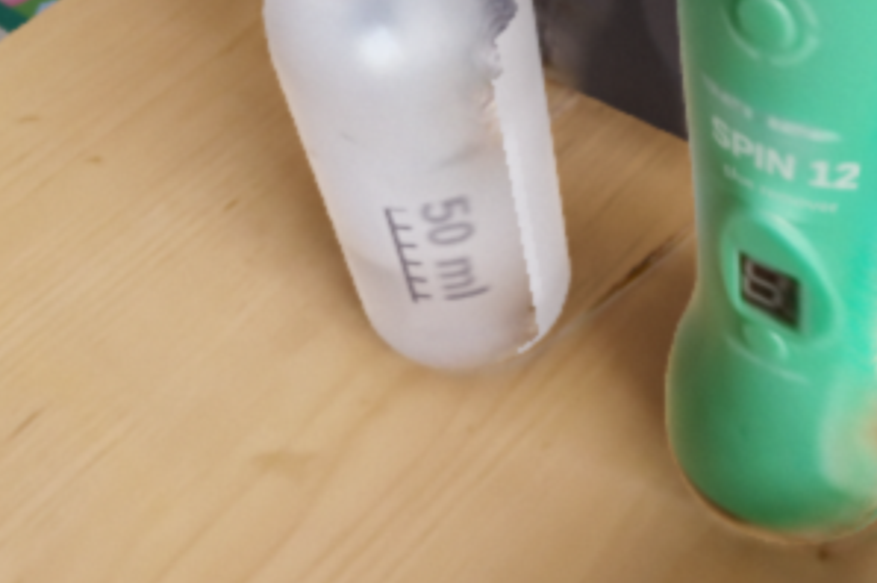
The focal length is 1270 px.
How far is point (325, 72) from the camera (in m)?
0.157
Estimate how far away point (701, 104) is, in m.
0.128
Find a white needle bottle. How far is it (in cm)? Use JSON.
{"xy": [395, 66], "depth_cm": 15.5}
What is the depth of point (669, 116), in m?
0.221
